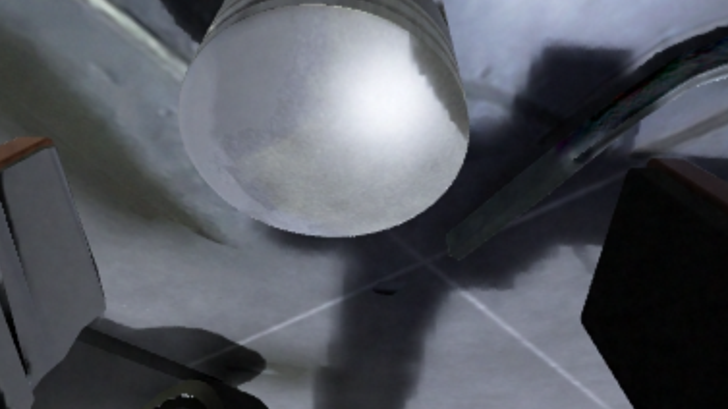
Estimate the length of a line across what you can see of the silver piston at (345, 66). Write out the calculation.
True span ≈ 5.1 cm
Opposite edges: (177, 105), (451, 42)
Span in pixels = √((451 − 177)² + (105 − 42)²) = 281 px
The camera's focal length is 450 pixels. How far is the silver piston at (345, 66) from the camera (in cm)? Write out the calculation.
Depth = focal length × true span ÷ span in pixels = 450 × 5.1 ÷ 281 = 8.2 cm
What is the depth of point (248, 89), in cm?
7.7
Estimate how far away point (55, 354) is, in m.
0.06
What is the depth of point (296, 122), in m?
0.08
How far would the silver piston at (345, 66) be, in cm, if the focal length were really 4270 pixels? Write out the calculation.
Depth = focal length × true span ÷ span in pixels = 4270 × 5.1 ÷ 281 = 77.5 cm
